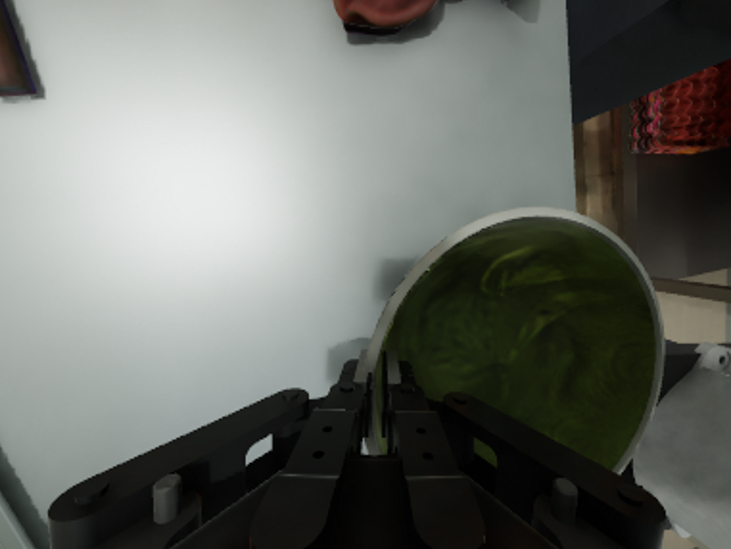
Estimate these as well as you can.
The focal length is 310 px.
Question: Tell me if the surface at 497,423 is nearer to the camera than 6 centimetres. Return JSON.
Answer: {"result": false}

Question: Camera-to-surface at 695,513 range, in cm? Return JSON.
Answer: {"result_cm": 22}

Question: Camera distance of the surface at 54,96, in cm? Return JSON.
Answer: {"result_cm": 19}

